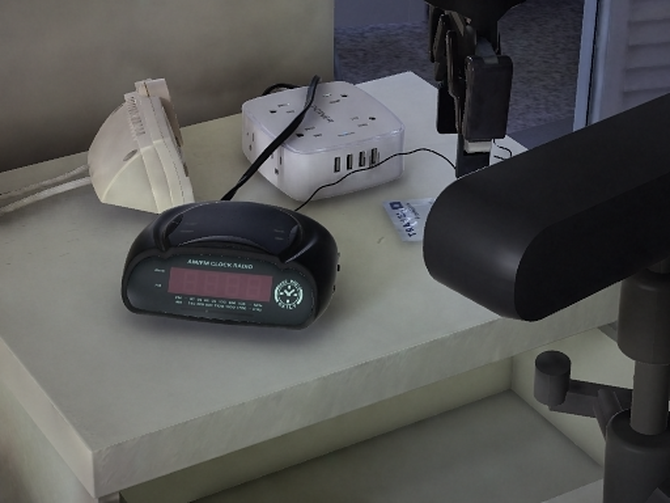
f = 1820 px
distance camera the black power cable at (255, 168)
Measure in metres. No need to be exact.

Roughly 1.3m.

Need the closer of the point at (190, 241) and the point at (422, 62) to the camera.

That's the point at (190, 241).

Of the two, the point at (230, 59) and the point at (665, 201), which one is farther back?

The point at (230, 59) is further away.

The point at (497, 66) — depth, in metres? No need to be exact.

The point at (497, 66) sits about 1.2m away.

What is the distance between the point at (230, 59) and the black power cable at (255, 168), measured point to point, in metres? No need to be exact.

~0.2m

From the camera, how far is the point at (394, 249), in metres? No need to be exact.

1.3m or so.

How far away from the viewer does the point at (649, 143) sit, in metres? No need to be exact.

Its depth is about 0.5m.

The point at (422, 62) to the point at (497, 66), how far, in metres? No need to be exact.

2.0m or so.

